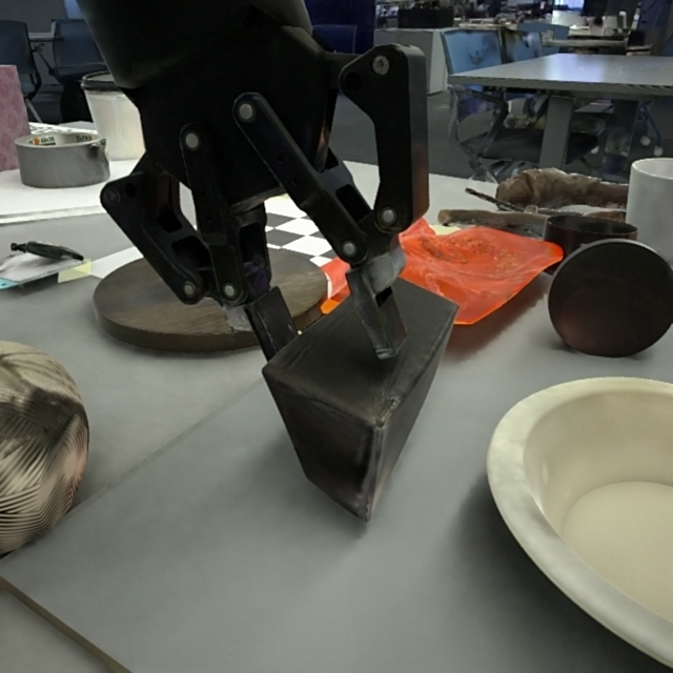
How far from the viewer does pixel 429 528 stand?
0.255 meters

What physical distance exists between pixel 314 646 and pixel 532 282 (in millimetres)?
357

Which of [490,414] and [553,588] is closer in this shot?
[553,588]

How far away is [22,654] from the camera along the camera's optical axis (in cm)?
21.1

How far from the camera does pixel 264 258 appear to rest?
261mm

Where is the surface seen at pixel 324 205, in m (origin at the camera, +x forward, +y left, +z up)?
(0.218, 0.004, 0.046)

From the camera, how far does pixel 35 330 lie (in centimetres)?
42.3

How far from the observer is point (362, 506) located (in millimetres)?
241

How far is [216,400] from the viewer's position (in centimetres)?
35.0

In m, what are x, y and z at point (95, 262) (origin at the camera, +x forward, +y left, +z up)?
(0.533, 0.208, 0.064)

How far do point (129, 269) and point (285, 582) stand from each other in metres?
0.322

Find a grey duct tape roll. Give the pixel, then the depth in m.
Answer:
(75, 156), 0.719 m

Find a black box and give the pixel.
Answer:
[357,429]

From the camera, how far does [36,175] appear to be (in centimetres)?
72.3

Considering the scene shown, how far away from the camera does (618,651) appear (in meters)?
0.206

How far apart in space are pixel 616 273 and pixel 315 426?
0.229 metres

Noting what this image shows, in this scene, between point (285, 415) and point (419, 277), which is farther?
point (419, 277)

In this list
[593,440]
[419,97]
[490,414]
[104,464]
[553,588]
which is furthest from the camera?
[490,414]

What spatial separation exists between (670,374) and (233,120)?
29.2cm
